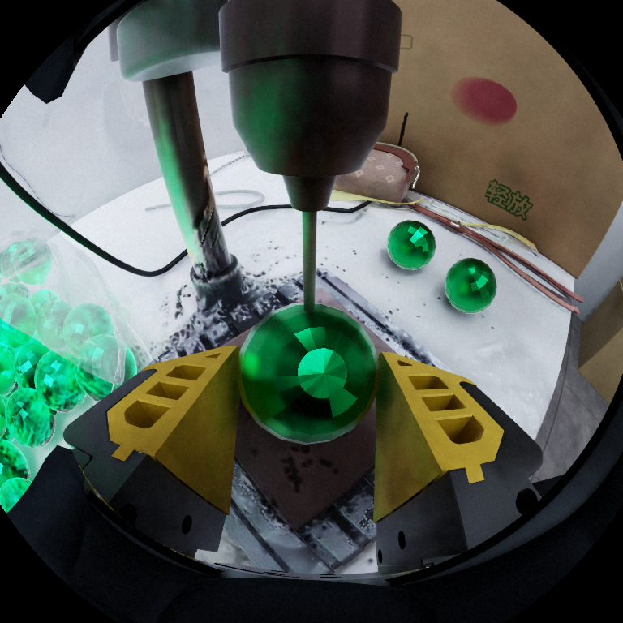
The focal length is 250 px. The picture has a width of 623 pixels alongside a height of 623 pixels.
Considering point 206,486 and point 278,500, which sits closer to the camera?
point 206,486

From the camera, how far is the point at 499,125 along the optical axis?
8.86 inches

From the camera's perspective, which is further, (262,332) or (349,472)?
(349,472)

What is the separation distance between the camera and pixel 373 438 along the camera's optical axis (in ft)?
0.38

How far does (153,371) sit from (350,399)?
0.196ft

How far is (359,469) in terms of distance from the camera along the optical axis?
106 millimetres

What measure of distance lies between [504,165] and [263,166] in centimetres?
42.6

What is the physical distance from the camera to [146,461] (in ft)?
0.11

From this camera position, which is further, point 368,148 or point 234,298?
point 234,298

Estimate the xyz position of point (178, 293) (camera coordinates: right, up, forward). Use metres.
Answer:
(-0.119, 0.016, 0.203)

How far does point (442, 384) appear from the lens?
6.7 cm

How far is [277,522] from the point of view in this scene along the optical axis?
96 millimetres

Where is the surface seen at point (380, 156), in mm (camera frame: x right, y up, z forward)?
(110, 248, 343)

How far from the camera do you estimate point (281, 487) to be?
0.10 m

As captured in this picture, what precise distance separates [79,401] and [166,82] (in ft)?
0.72

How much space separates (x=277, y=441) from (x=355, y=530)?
0.07 m

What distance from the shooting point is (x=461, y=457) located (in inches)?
1.43
